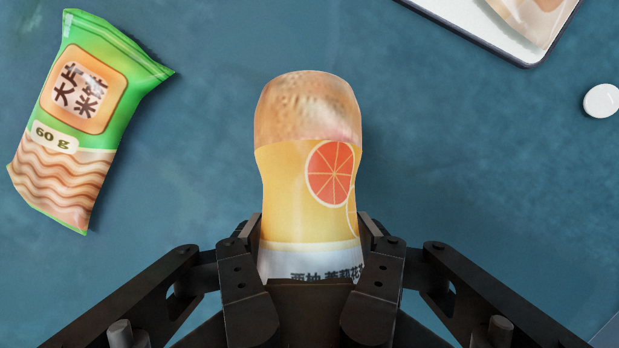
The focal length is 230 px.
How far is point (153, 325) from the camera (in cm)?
7.7
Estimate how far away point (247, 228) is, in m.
0.12
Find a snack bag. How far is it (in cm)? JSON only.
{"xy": [83, 157], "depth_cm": 20.6}
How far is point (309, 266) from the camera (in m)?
0.11
